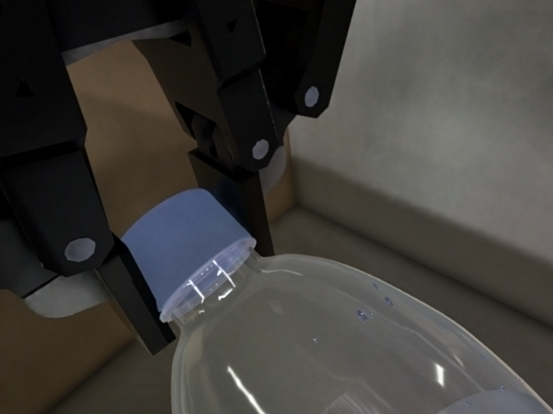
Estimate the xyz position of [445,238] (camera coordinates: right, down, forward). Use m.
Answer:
(0.116, 0.021, 0.246)

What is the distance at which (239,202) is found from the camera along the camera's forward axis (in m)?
0.102

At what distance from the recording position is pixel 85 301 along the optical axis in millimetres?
88

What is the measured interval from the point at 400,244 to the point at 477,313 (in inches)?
2.85

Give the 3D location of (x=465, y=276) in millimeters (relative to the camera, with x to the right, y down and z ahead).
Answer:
(134, 49, 252)

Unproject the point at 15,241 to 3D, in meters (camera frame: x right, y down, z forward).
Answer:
(-0.043, 0.006, 0.073)

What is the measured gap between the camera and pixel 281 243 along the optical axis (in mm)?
310

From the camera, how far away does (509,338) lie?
0.222 meters

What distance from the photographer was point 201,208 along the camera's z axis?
10.0cm

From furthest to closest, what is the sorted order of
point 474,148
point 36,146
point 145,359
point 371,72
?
point 145,359
point 371,72
point 474,148
point 36,146

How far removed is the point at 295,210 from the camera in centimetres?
33.8

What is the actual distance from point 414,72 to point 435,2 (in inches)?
1.38

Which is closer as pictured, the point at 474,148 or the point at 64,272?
the point at 64,272

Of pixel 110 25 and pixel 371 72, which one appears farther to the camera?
pixel 371 72

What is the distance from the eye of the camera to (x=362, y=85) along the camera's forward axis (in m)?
0.227

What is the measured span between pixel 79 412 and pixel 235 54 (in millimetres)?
236

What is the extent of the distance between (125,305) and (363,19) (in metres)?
0.185

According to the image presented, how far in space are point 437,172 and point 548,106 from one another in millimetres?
72

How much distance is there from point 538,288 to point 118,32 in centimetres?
25.2

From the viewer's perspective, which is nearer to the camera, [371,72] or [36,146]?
[36,146]

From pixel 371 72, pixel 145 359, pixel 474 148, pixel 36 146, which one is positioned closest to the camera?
pixel 36 146

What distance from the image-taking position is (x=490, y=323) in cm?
23.2

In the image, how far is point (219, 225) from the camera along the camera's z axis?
9.9 cm
